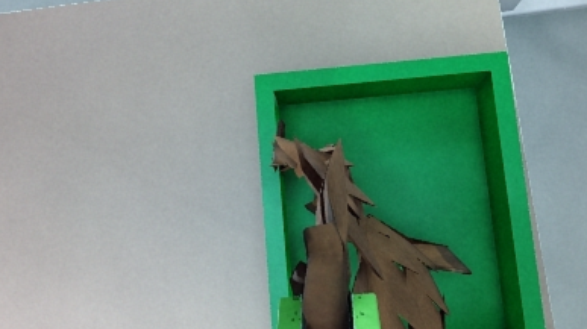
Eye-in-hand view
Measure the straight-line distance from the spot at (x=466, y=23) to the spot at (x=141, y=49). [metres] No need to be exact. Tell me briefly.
Estimated: 0.44 m.
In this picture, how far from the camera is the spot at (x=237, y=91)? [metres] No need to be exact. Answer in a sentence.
It's about 0.73 m away.
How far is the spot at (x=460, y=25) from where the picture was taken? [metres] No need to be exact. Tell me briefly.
Looks like 0.72 m.
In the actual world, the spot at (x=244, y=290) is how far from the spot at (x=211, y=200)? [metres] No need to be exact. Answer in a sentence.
It's about 0.12 m.
